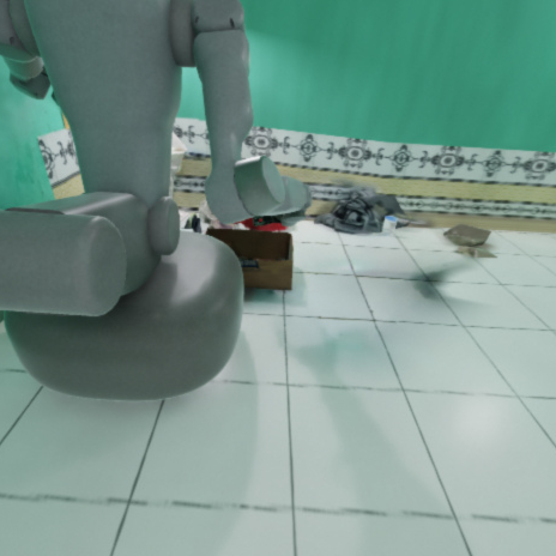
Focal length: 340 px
Judging by depth only, is pixel (164,181) nearer to the viewer than the grey cloth seen at (356,222)?
Answer:
Yes.
Tell me the distance between the camera and pixel (38,68). In centimeters, please.
Answer:
84.8 cm.
Is it pixel (102,121) or pixel (364,217) that's farther from the camera?
Answer:
Pixel (364,217).
Taking depth into account, what's the distance between the grey cloth seen at (356,222) and pixel (38,68)? In centimeters, please.
Answer:
145.9 cm.
If you stretched a string from pixel (364,217) straight to pixel (164,181), how long would it be? In centimeters, please.
Answer:
131.5 cm.
Depth-wise, how much farther is pixel (112,11) than pixel (31,290)? In centimeters, please.
Answer:
14.8 cm.
Estimate the camera's range to pixel (116,270). In centimeters, please.
Answer:
52.3 cm.
